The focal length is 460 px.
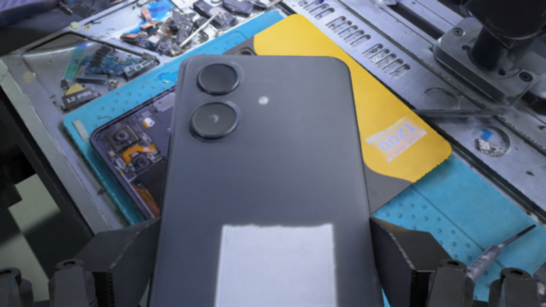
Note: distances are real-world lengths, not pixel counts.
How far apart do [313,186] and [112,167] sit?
15.0 cm

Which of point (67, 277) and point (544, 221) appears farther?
point (544, 221)

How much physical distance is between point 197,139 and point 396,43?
213 mm

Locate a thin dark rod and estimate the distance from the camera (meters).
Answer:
[481,114], 0.298 meters

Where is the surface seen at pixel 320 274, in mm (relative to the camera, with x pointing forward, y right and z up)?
(155, 16, -41)

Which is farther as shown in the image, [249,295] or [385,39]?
[385,39]

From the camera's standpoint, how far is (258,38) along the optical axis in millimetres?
343

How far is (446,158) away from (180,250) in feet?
0.608

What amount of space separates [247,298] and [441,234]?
5.90 inches

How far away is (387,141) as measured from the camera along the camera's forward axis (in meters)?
0.289

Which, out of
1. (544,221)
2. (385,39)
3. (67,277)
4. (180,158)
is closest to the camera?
(67,277)

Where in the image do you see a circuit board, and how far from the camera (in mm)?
(133, 65), 334 mm

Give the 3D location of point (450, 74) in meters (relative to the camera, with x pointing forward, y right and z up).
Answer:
(0.322, 0.124, 0.055)

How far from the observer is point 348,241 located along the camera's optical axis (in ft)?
0.530

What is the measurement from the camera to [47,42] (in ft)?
1.161

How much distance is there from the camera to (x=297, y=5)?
0.368m

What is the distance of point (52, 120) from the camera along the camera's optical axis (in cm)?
30.9

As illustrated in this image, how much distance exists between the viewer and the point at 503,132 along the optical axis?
29.8 centimetres

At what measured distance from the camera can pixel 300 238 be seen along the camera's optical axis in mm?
162
